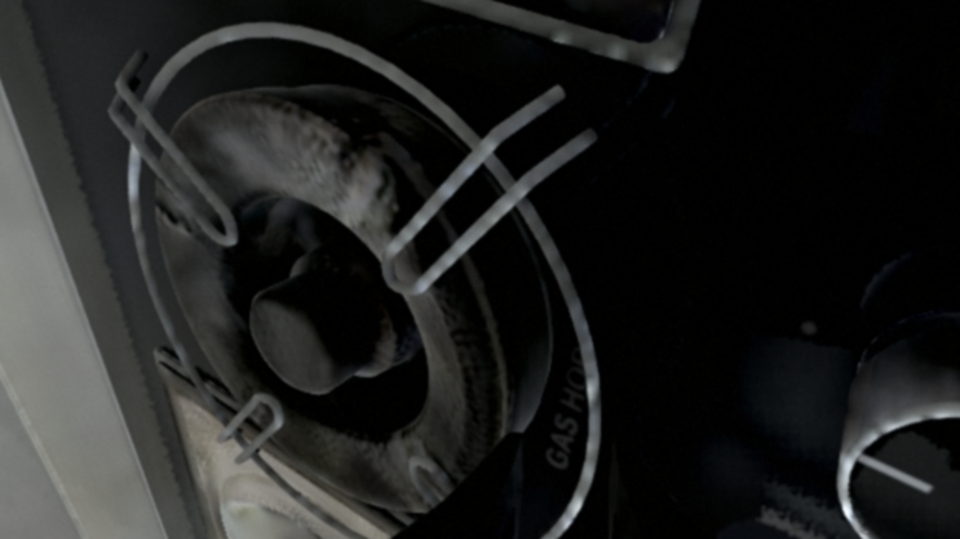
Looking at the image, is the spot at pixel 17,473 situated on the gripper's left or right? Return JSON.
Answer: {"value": "left"}
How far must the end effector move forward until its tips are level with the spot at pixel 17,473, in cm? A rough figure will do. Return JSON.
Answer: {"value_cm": 17}
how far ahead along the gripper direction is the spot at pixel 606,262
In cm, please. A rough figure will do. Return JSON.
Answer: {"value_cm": 4}
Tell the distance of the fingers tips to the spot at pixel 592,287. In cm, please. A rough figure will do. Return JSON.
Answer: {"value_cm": 5}
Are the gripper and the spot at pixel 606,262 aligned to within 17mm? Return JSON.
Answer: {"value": false}
